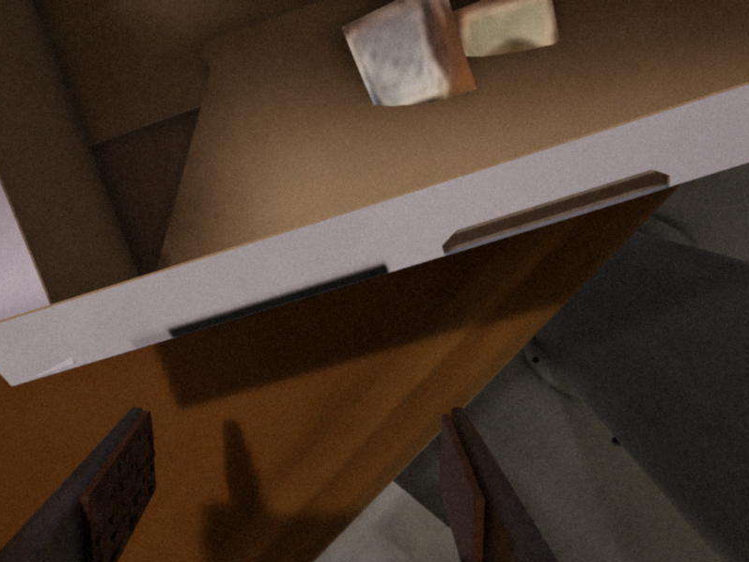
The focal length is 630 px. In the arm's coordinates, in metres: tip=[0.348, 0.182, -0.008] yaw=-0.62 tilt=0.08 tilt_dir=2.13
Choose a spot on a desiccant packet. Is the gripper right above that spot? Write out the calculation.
Desiccant packet: pixel (414, 36)
Going straight down, the gripper lands at: (321, 370)
Offset right in the image ~ 0.035 m
Offset up in the image ~ 0.127 m
Image right, in the arm's axes = (cos(yaw), sin(yaw)) = (cos(-0.62), sin(-0.62)) = (0.814, -0.581)
Image up, in the arm's axes = (-sin(yaw), cos(yaw)) = (0.581, 0.814)
Move = offset right * image right + offset up * image up = 0.035 * (0.814, -0.581) + 0.127 * (0.581, 0.814) = (0.102, 0.083) m
Target = tip + move = (0.348, 0.182) + (0.102, 0.083) = (0.450, 0.265) m
Distance to move = sqrt(0.102**2 + 0.083**2) = 0.132 m
Lined up (within 0.02 m)? 0.132 >= 0.02, so no
